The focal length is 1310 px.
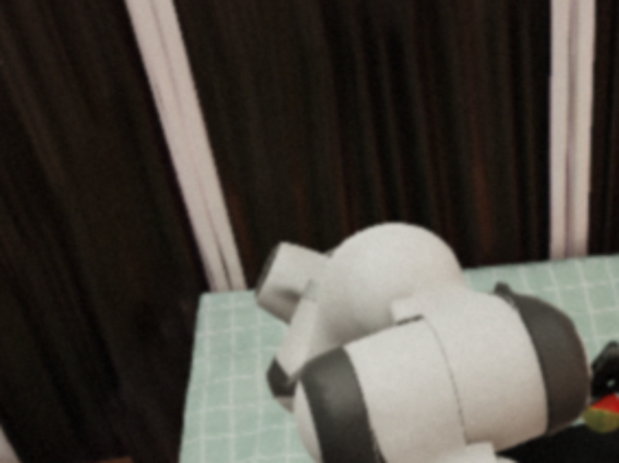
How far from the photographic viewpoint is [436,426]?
923 millimetres

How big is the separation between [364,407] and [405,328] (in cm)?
7.5

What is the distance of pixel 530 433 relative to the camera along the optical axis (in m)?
0.954

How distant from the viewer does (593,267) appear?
1.850 meters

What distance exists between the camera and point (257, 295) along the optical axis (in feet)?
4.634

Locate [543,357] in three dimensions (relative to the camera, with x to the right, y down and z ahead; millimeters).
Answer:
(165, 89, 934)

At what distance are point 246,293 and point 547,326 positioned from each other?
99.4 cm

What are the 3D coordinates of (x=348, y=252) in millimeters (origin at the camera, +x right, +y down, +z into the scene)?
(31, 17, 1041)

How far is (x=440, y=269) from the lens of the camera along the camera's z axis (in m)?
1.005

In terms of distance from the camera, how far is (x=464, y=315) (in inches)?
37.90

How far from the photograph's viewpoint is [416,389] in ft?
3.026

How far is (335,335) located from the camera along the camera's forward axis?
3.657 feet

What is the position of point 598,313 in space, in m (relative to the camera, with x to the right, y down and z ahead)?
(0.388, 0.112, 1.792)

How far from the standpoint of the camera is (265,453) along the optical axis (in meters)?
1.708
